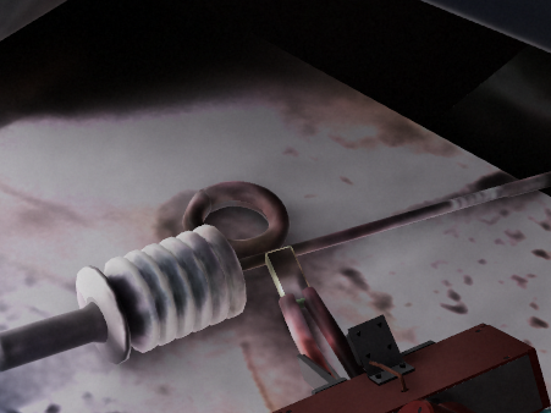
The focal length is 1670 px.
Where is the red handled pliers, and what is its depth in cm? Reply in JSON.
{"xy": [285, 260], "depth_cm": 128.1}
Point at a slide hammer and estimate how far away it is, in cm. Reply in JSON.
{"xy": [155, 292], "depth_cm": 125.0}
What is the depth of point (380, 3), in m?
2.55
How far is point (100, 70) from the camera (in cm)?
154.4
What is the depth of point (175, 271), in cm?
125.5
